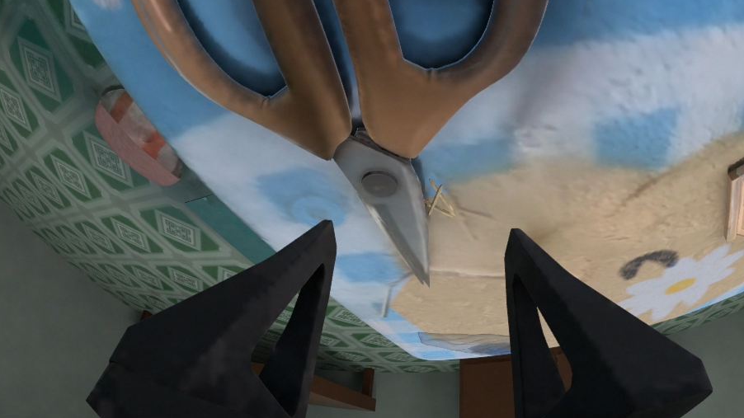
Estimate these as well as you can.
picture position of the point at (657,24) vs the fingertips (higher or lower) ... higher
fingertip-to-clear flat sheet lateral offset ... right 2.5 centimeters
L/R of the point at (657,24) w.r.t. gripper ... right
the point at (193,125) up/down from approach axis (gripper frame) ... up 2.8 centimeters
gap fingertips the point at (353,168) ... 3.7 centimeters
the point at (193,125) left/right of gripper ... left
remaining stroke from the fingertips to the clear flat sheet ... 7.5 centimeters
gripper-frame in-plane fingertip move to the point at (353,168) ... left 2.6 centimeters, then up 1.3 centimeters
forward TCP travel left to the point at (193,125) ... 2.6 centimeters
